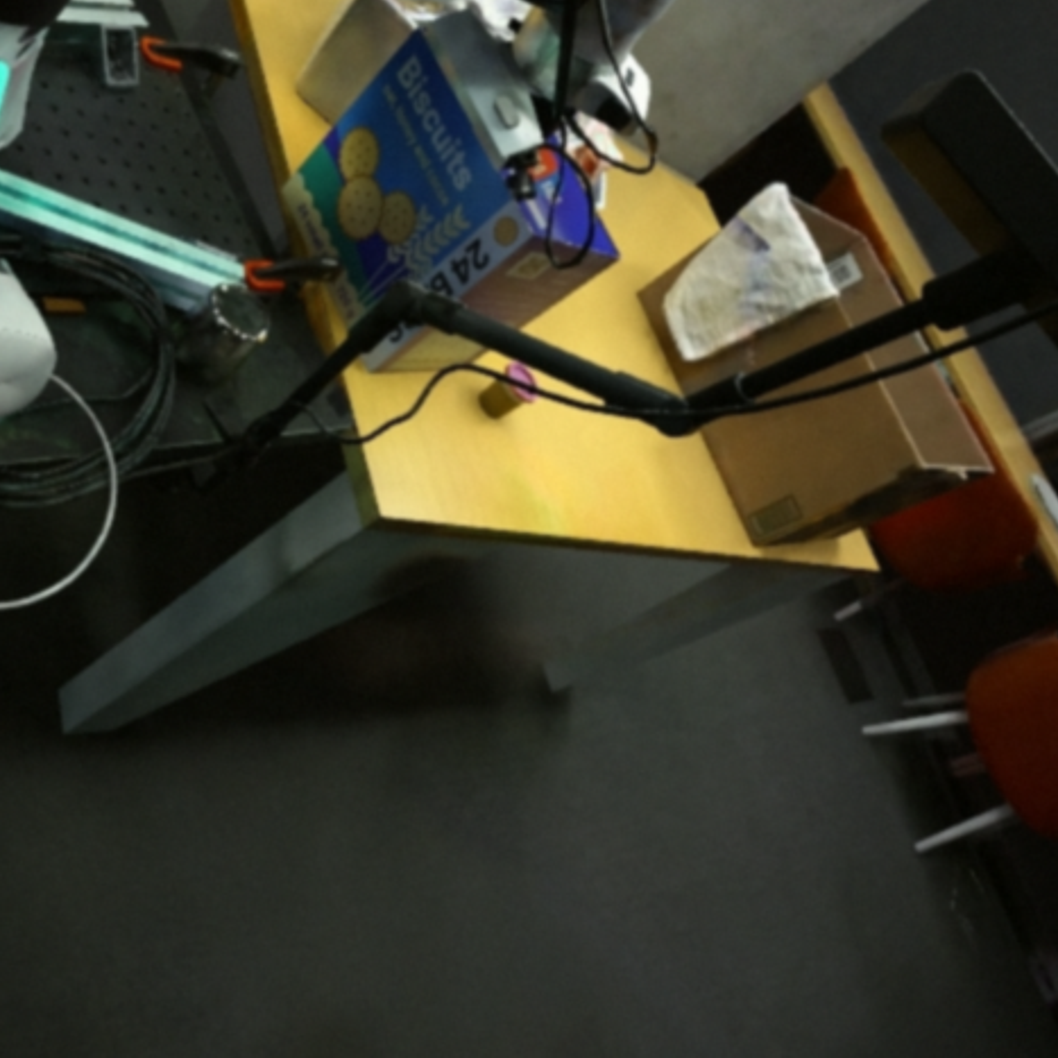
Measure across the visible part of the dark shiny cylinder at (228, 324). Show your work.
Actual size ~ 9.1 cm
Endpoints: (180, 373), (256, 297)
Size in the image = sqrt((256 - 180)**2 + (373 - 297)**2) = 107 px
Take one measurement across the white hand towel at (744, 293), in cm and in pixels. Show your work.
Actual size ~ 16.3 cm
Endpoints: (717, 235), (763, 332)
Size in the image = sqrt((763 - 717)**2 + (332 - 235)**2) = 107 px
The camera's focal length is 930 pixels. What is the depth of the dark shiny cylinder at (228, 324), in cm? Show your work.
Distance from the camera = focal length * actual size / size in the image = 930 * 9.1 / 107 = 79.1 cm
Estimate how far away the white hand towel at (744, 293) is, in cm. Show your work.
Distance from the camera = focal length * actual size / size in the image = 930 * 16.3 / 107 = 141.7 cm
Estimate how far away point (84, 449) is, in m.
0.696
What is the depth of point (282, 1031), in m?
1.377
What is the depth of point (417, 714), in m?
1.842
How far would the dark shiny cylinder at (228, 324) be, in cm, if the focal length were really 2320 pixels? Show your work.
Distance from the camera = focal length * actual size / size in the image = 2320 * 9.1 / 107 = 197.3 cm
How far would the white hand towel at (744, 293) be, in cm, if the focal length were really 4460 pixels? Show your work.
Distance from the camera = focal length * actual size / size in the image = 4460 * 16.3 / 107 = 679.4 cm
